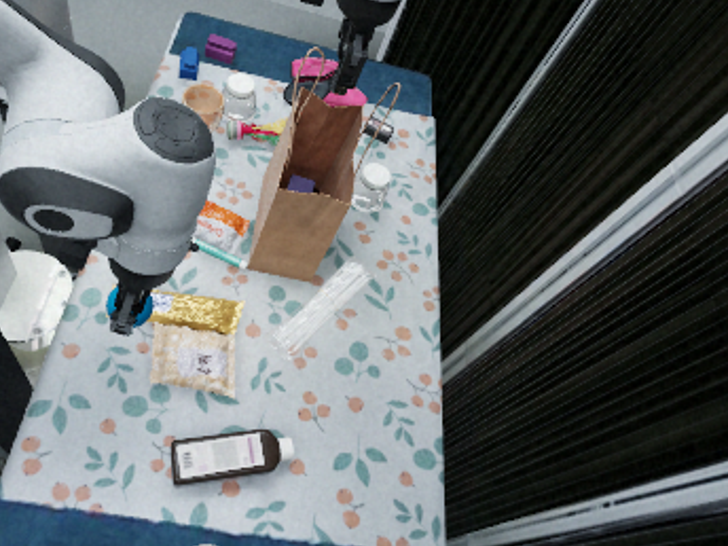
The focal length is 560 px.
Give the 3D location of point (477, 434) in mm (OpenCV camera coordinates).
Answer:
(217, 319, 1149)

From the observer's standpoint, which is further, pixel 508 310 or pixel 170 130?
pixel 508 310

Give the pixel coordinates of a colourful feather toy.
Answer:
(250, 130)

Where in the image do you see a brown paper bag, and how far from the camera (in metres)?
[307,240], 0.875 metres

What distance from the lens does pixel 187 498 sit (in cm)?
73.9

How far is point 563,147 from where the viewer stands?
3.523ft

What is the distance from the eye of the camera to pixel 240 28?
125.4cm

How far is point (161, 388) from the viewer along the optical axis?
0.799m

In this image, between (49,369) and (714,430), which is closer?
(714,430)

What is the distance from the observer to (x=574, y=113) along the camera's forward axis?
1.054 m

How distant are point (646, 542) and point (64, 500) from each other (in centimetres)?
68.8

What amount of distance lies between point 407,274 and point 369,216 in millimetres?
136

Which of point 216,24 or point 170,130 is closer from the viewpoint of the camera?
point 170,130

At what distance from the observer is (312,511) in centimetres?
78.5

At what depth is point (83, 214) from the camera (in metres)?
0.435

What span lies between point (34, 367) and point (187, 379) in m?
0.757

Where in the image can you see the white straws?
[354, 271]

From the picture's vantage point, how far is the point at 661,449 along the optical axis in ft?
2.252

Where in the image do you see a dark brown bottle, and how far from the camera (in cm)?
[208, 468], 72.7 cm

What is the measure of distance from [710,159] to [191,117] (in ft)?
2.163

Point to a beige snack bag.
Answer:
(210, 354)

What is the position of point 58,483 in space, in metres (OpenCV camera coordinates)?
(-0.401, 0.276, 0.695)
